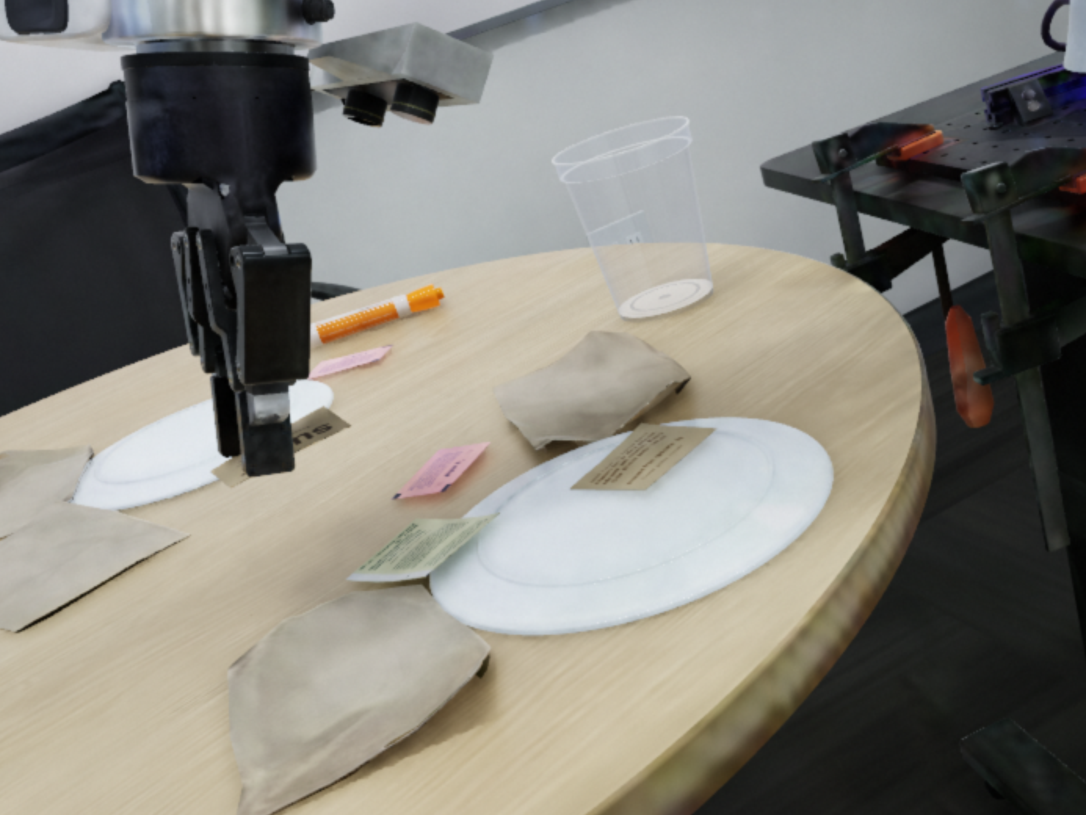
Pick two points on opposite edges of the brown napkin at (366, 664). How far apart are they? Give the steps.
Real size ≈ 10.4 cm
Edges: (233, 753), (446, 611)
Size in the image = √((446 − 233)² + (753 − 611)²) = 256 px
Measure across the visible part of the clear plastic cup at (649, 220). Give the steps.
Real size ≈ 7.5 cm
Edges: (587, 239), (698, 206)
Size in the image = √((698 − 587)² + (239 − 206)²) = 116 px
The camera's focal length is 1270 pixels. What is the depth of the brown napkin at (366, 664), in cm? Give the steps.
Distance from the camera = focal length × real size ÷ size in the image = 1270 × 10.4 ÷ 256 = 51.6 cm
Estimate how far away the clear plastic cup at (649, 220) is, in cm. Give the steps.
Distance from the camera = focal length × real size ÷ size in the image = 1270 × 7.5 ÷ 116 = 82.1 cm
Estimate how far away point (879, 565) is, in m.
0.514
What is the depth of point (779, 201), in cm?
229.3
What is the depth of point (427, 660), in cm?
50.7
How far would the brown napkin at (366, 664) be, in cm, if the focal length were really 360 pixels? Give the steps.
Distance from the camera = focal length × real size ÷ size in the image = 360 × 10.4 ÷ 256 = 14.6 cm
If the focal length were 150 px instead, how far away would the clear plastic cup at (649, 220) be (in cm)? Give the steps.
Distance from the camera = focal length × real size ÷ size in the image = 150 × 7.5 ÷ 116 = 9.7 cm
